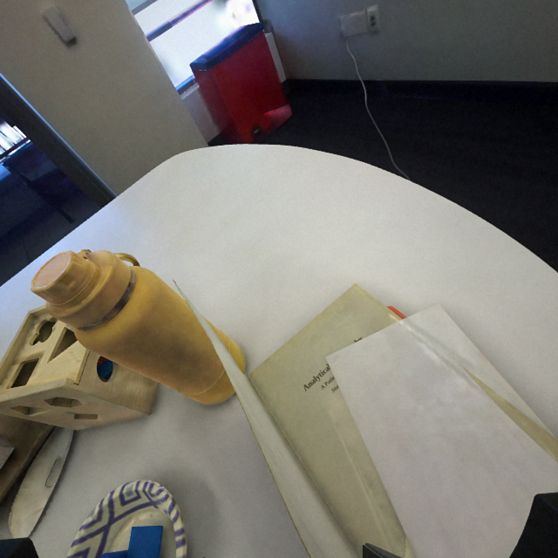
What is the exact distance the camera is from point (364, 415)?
0.290m

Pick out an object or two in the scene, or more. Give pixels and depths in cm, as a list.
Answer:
- book [291,384]: 33.6 cm

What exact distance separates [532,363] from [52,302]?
444mm

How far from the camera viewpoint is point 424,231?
442 millimetres

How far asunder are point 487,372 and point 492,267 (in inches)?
6.35

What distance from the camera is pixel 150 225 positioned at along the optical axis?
0.744 meters

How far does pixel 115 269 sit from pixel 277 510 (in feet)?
0.944

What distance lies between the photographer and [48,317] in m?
0.426

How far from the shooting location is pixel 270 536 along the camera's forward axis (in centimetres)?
29.6

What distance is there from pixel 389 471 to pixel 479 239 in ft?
1.042

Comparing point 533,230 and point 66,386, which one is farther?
point 533,230

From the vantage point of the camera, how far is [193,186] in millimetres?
784

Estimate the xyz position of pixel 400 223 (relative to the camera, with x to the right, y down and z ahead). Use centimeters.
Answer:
(19.1, -8.7, 46.6)

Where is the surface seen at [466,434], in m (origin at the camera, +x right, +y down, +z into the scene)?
(0.160, 0.132, 0.252)

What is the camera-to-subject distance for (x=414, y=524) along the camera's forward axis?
0.233m

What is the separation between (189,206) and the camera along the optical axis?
2.395 ft

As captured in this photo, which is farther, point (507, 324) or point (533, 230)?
point (533, 230)

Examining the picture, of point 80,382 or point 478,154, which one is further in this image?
point 478,154
